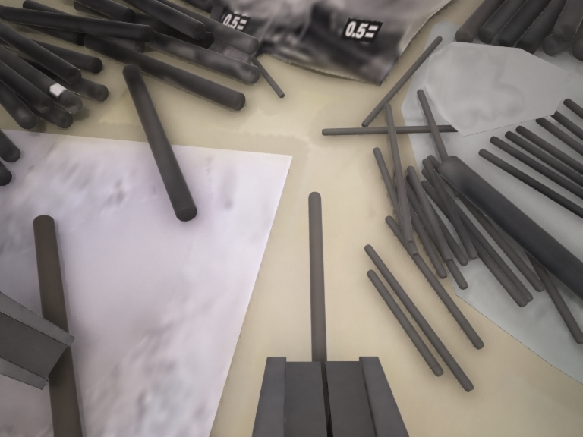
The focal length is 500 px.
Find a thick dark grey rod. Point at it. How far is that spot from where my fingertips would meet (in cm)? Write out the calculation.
Where the fingertips would meet: at (322, 403), depth ~ 11.2 cm
Thick dark grey rod: at (571, 273), depth ~ 18.9 cm
Ahead = object depth - fingertip depth = 18.9 - 11.2 = 7.7 cm
Right of the fingertips ~ 9.9 cm
Down from the fingertips ~ -2.0 cm
Distance = sqrt(ahead**2 + right**2 + down**2) = sqrt(7.7**2 + 9.9**2 + (-2.0)**2) = 12.7 cm
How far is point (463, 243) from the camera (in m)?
0.213
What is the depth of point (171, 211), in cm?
26.0
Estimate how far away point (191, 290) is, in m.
0.231
